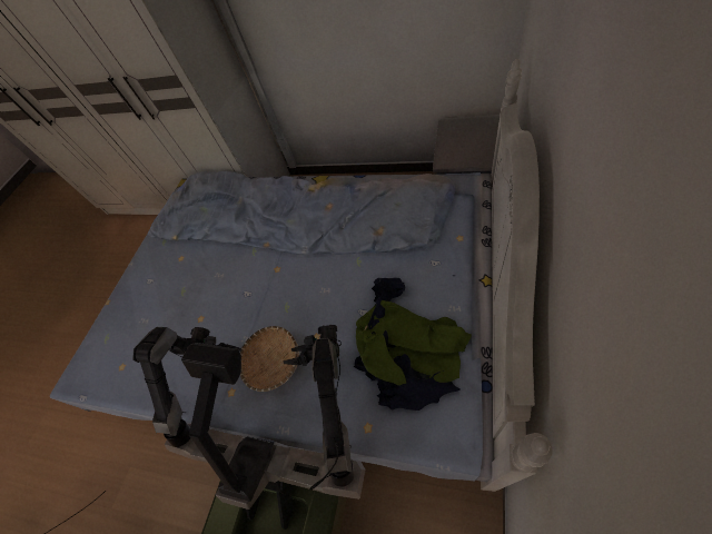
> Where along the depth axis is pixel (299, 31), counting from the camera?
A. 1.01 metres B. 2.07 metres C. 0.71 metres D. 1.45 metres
B
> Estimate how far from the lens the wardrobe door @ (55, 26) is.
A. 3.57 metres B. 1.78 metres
B
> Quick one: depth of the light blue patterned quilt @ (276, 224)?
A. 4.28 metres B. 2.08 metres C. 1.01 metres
B
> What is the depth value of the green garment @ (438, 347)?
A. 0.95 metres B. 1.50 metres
B
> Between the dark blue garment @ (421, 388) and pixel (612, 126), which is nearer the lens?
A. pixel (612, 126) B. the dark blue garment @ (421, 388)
A
